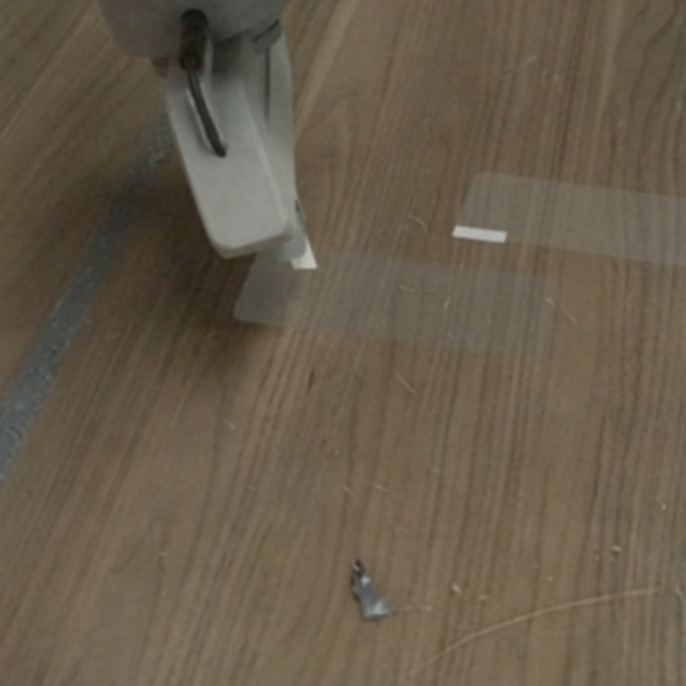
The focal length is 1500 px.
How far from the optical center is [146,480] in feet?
2.266

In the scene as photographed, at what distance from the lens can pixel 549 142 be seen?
0.882 meters

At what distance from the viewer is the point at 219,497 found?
682mm

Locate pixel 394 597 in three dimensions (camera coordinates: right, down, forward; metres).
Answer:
(0.022, 0.108, 0.636)

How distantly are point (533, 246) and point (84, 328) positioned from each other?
24.3 centimetres

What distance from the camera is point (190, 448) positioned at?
0.705 meters

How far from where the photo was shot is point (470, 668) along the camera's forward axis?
60.8cm

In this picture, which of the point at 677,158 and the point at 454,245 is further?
the point at 677,158

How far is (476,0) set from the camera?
3.303ft

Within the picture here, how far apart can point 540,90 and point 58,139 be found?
0.966ft

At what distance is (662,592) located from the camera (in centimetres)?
63.3

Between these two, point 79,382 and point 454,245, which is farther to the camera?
point 454,245

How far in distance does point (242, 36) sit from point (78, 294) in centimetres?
20.5

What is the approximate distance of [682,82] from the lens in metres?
0.925

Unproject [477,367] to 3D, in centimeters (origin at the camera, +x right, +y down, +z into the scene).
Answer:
(6.7, 1.2, 74.1)

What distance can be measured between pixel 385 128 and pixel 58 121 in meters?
0.199

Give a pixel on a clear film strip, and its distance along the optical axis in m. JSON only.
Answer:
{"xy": [461, 321], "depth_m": 0.712}

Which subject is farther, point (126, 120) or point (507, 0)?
point (507, 0)
